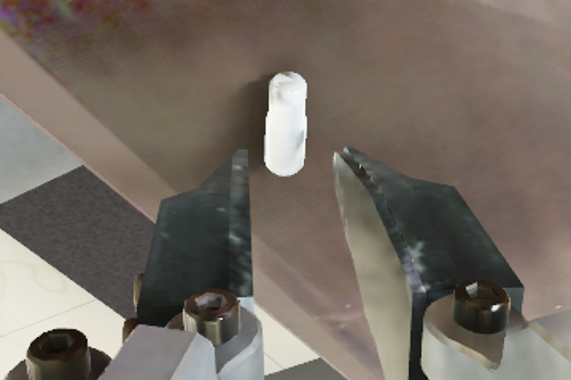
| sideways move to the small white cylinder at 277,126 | 0.1 inches left. |
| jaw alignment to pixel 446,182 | 1.5 inches right, then 0.6 inches down. |
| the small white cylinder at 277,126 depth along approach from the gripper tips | 0.2 inches. |
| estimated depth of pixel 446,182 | 6.5 inches. |
